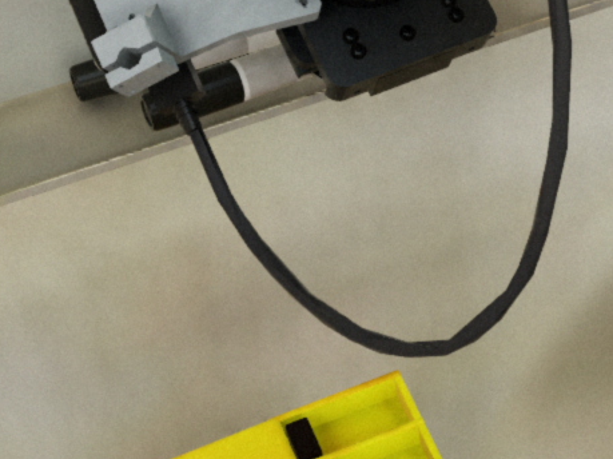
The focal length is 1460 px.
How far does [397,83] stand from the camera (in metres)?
0.510

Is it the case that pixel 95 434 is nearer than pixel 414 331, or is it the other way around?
pixel 95 434

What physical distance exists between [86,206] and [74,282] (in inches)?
2.11

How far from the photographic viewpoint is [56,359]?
2.597ft

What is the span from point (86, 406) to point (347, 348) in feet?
0.541

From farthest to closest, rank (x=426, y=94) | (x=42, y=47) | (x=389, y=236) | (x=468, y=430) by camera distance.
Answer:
(x=468, y=430)
(x=389, y=236)
(x=426, y=94)
(x=42, y=47)

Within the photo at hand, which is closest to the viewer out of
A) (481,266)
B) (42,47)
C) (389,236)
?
(42,47)

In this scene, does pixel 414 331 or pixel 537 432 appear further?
pixel 537 432

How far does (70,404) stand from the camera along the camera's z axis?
82.4cm

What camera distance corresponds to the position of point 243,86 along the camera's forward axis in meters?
0.585

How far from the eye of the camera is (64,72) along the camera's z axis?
2.065 feet

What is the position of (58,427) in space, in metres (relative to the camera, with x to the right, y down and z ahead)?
(-0.141, 0.112, 0.834)

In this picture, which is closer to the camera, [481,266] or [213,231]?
[213,231]

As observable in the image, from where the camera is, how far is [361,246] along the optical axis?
0.828 meters

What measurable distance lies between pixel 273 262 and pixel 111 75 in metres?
0.079

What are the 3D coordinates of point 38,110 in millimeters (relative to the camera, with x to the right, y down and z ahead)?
(-114, -51, 623)

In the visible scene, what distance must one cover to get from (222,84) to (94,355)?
0.876 ft

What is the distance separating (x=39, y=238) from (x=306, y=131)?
14.4cm

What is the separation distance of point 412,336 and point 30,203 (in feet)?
0.985

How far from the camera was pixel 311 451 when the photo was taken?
531mm

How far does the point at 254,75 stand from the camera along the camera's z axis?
1.921ft

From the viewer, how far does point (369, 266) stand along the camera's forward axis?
844 millimetres

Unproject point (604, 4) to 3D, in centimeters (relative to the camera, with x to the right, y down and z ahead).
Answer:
(13.3, -10.0, 64.8)
